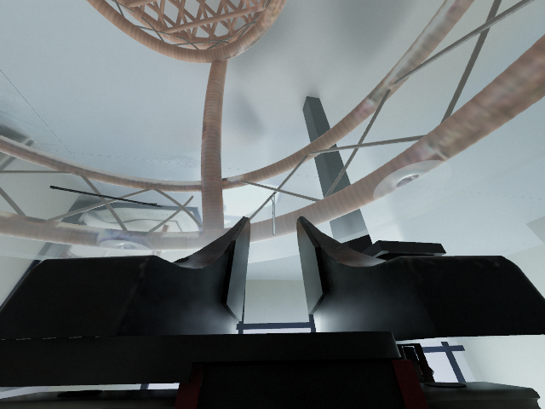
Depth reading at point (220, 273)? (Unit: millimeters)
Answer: 77
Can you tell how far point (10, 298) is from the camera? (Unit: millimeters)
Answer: 30
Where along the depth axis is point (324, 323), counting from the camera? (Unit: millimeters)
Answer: 92
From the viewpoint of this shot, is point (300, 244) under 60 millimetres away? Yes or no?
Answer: No
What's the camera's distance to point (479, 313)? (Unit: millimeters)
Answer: 28
